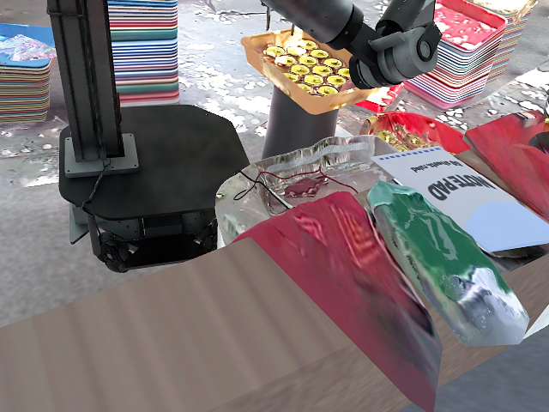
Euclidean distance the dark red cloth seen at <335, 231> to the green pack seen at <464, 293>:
0.18 metres
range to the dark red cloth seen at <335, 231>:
0.67 metres
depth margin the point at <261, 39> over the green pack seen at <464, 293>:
1.09 metres
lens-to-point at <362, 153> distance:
1.31 metres
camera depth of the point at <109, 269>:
1.49 metres
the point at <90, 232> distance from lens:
1.32 metres
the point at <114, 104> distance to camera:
1.24 metres
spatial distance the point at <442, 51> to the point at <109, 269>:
1.83 metres
